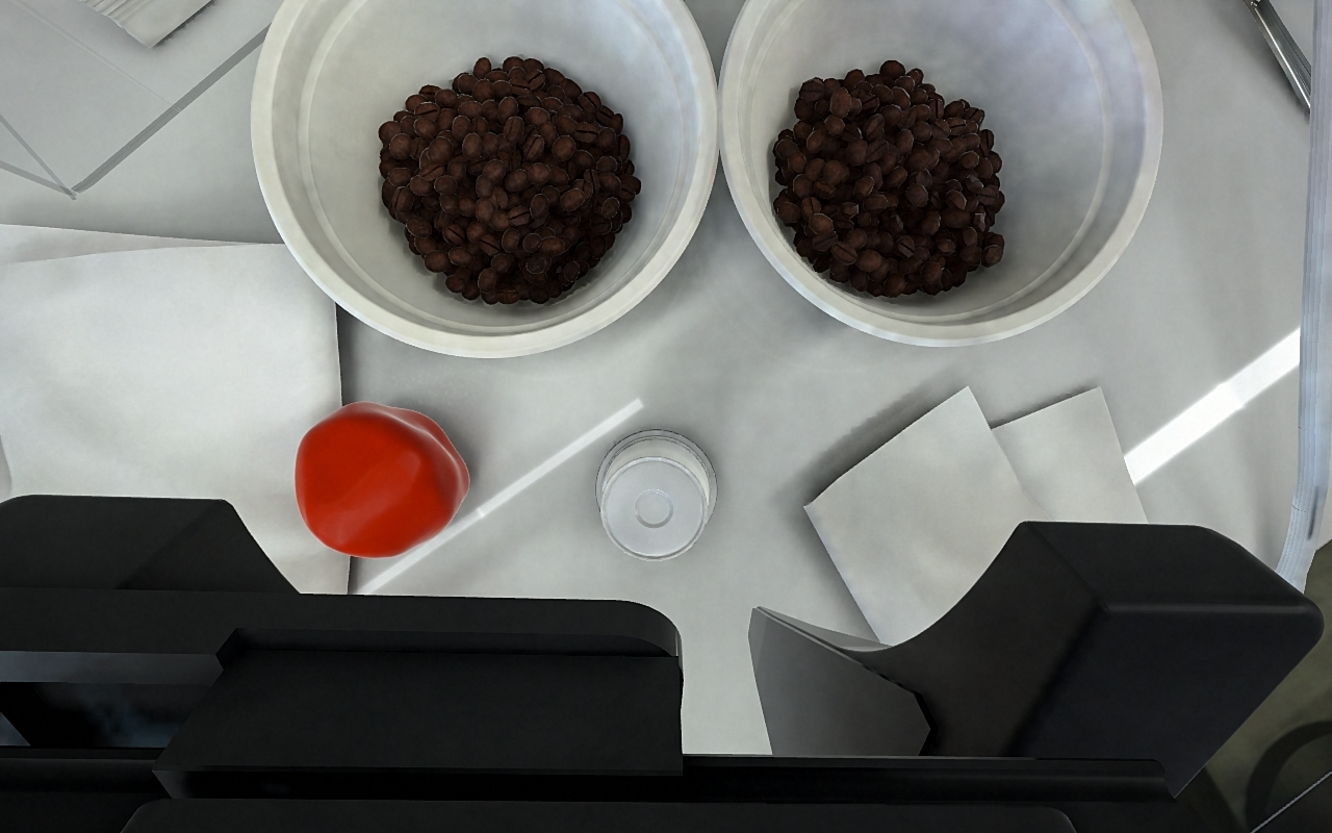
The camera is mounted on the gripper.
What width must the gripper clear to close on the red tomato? ~6 centimetres
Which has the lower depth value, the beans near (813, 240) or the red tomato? the red tomato
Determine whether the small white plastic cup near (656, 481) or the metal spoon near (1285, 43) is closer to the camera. the small white plastic cup
